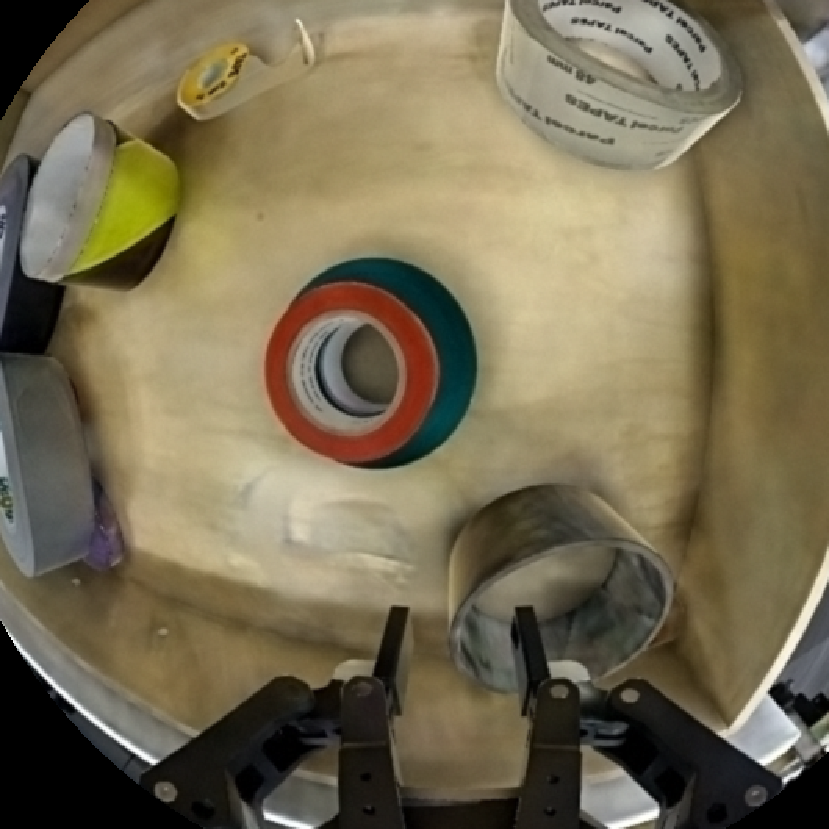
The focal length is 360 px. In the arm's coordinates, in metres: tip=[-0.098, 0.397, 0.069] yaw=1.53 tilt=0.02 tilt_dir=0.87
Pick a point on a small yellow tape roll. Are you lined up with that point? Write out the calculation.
Small yellow tape roll: pixel (207, 85)
Where the gripper would land: (459, 578)
Offset right in the picture ~ -0.142 m
Offset up in the picture ~ 0.253 m
Picture right, in the arm's axes = (cos(yaw), sin(yaw)) = (cos(1.53), sin(1.53)) = (0.041, 0.999)
Picture up, in the arm's axes = (-sin(yaw), cos(yaw)) = (-0.999, 0.041)
Move = offset right * picture right + offset up * picture up = -0.142 * (0.041, 0.999) + 0.253 * (-0.999, 0.041) = (-0.259, -0.131) m
Goal = tip + move = (-0.098, 0.397) + (-0.259, -0.131) = (-0.357, 0.266) m
Length of the move = sqrt((-0.259)**2 + (-0.131)**2) = 0.290 m
Lined up (within 0.02 m)? 0.290 >= 0.02, so no
